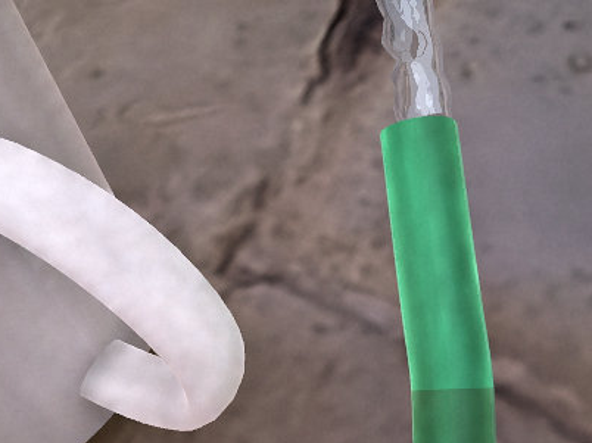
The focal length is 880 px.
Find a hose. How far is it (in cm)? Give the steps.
Position in the image: (433, 144)
Edge pixels: (403, 331), (484, 320)
Span in the image = √((484 - 403)² + (331 - 320)²) = 82 px
Physical span ≈ 1.3 cm
Depth = focal length · physical span / span in the image = 880 · 1.3 / 82 = 14.0 cm
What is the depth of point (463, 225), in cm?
14.2
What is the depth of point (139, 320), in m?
0.127
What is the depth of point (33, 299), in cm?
15.8
